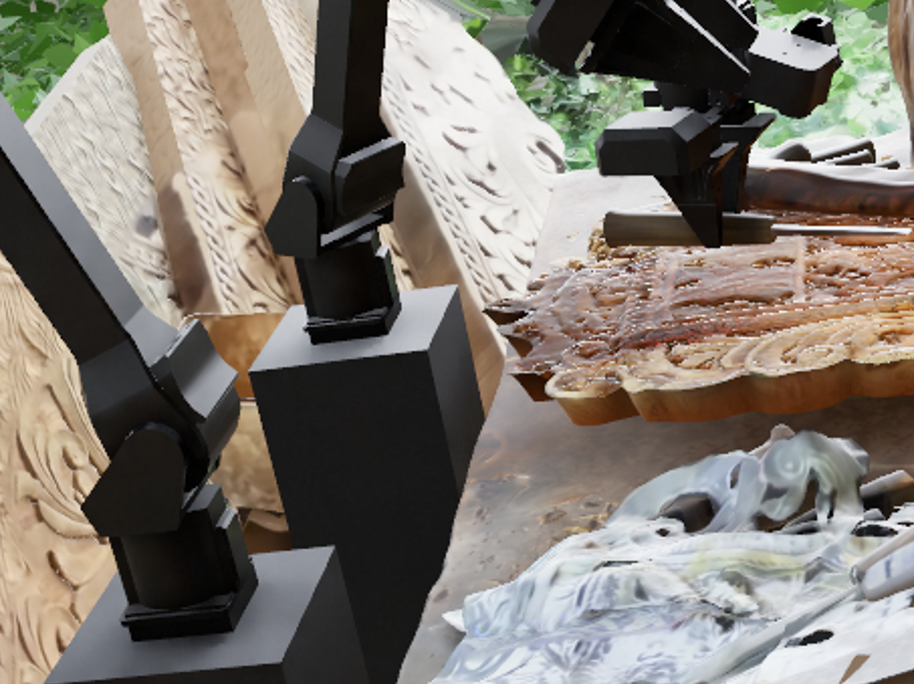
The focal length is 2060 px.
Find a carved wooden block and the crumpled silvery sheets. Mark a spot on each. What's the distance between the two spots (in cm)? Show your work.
Carved wooden block: pixel (265, 174), depth ≈ 319.1 cm
Crumpled silvery sheets: pixel (777, 475), depth ≈ 108.6 cm
Gap across the image ≈ 78.8 cm
Depth gap = 319.1 − 108.6 = 210.5 cm
Distance = √(gap across the image² + depth gap²) = √(78.8² + 210.5²) = 224.8 cm
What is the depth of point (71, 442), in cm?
223.5
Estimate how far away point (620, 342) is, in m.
1.276
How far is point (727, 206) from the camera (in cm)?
130.6
